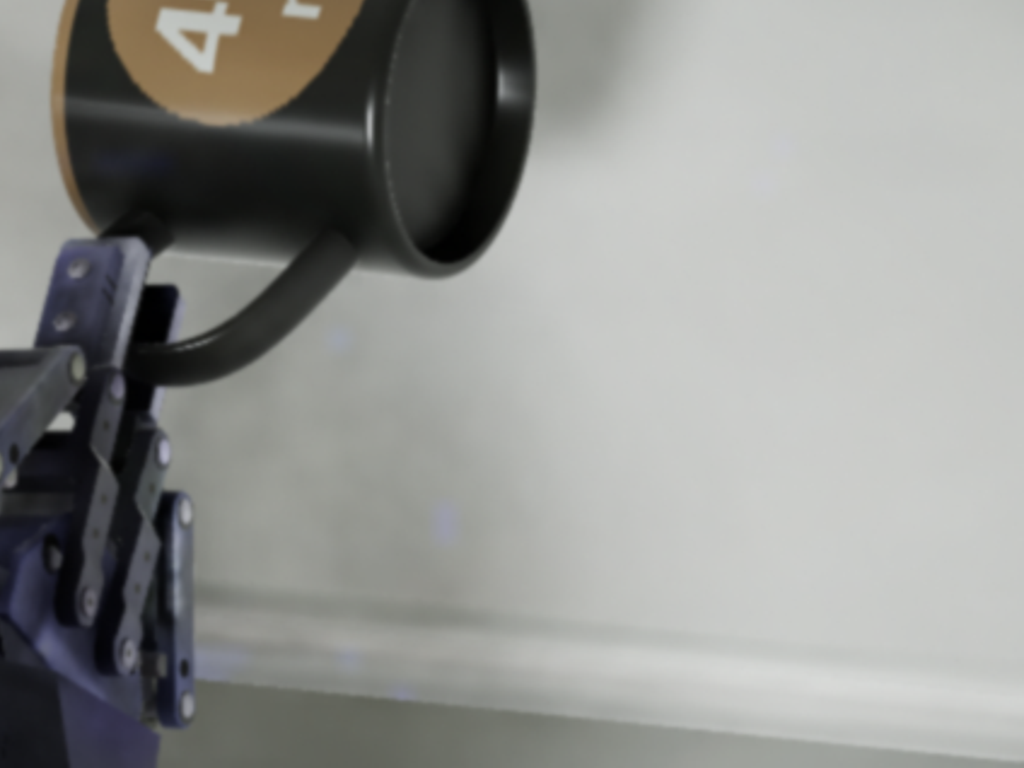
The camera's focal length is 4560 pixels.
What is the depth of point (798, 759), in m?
1.37
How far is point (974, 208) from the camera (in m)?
1.23
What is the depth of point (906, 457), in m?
1.19
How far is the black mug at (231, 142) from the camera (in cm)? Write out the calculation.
Physical size ~ 12.2 cm
Endpoints: (53, 142), (530, 142)
Size in pixels = 530 - 53 = 477 px
Distance = focal length * physical size / size in pixels = 4560 * 12.2 / 477 = 116.6 cm
